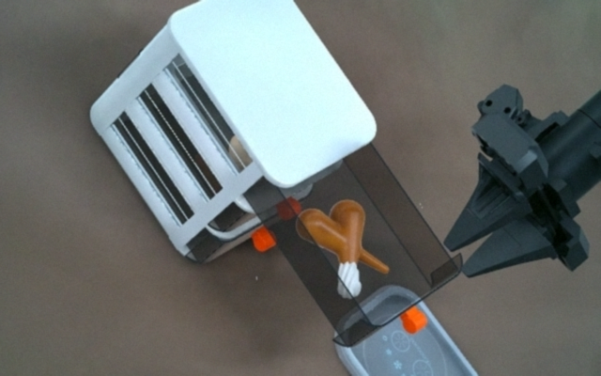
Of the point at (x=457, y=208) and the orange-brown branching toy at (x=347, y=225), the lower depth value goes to the orange-brown branching toy at (x=347, y=225).
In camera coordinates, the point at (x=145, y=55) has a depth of 1.48 m.
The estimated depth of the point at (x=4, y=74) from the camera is 1.53 m.
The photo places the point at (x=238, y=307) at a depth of 1.55 m.
